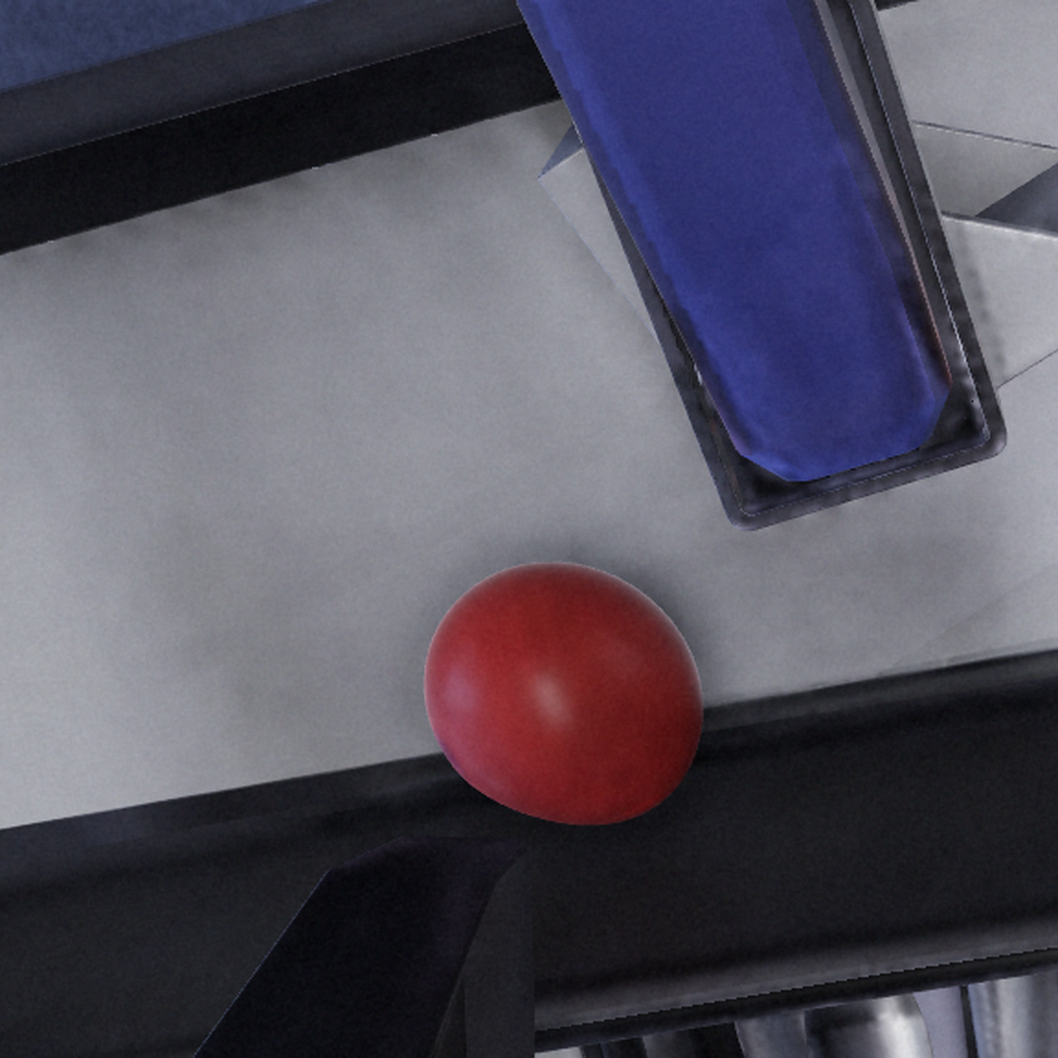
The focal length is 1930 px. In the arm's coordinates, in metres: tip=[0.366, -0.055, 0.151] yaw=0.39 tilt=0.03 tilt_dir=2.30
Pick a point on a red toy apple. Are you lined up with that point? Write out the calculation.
Red toy apple: pixel (572, 675)
Going straight down, the gripper lands at: (833, 523)
Offset right in the image ≈ -0.028 m
Offset up in the image ≈ -0.005 m
Image right, in the arm's axes = (cos(yaw), sin(yaw)) = (cos(0.39), sin(0.39)) = (0.925, 0.380)
Image up, in the arm's axes = (-sin(yaw), cos(yaw)) = (-0.380, 0.925)
Move = offset right * image right + offset up * image up = -0.028 * (0.925, 0.380) + (-0.005) * (-0.380, 0.925) = (-0.024, -0.015) m
Target = tip + move = (0.366, -0.055) + (-0.024, -0.015) = (0.342, -0.070) m
Length of the move = sqrt((-0.024)^2 + (-0.015)^2) = 0.028 m
Lined up (within 0.02 m)? 0.028 >= 0.02, so no
